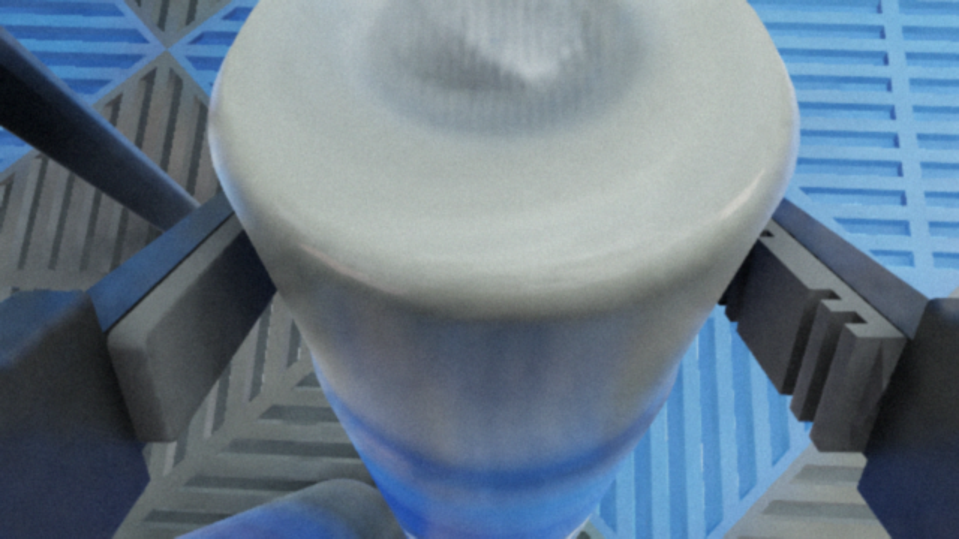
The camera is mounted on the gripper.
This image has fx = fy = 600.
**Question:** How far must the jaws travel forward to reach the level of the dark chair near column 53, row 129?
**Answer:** 10.3 centimetres

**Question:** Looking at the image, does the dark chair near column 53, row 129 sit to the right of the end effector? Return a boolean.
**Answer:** False

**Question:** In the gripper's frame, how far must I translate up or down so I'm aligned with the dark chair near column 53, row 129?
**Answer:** 1.5 centimetres down

